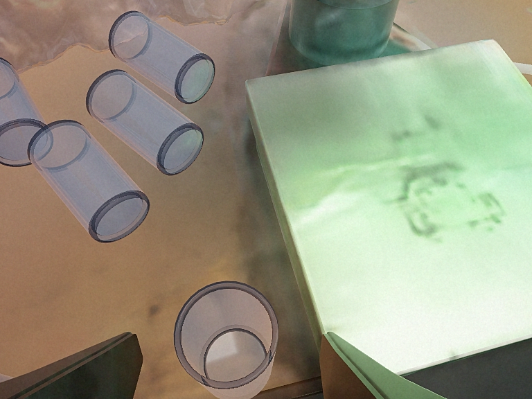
(1) is the point at (x=494, y=232) on the gripper's right side
Write 1 for yes and 0 for no.
Solution: 1
(2) Tell me whether the point at (x=379, y=93) or the clear tube at (x=224, y=316) is closer to the end effector's fingertips.
Solution: the clear tube at (x=224, y=316)
(3) if the hand moves 20 mm straight ahead, does it still fall short of the point at (x=494, y=232)
Write 1 for yes and 0 for no.
Solution: 1
(4) State the lateral offset of the point at (x=260, y=113) with respect to the gripper tips.
Solution: right 7 mm
(5) How deep is the point at (x=260, y=113) relative to the fingertips, in the gripper's pointing direction?
Solution: 98 mm
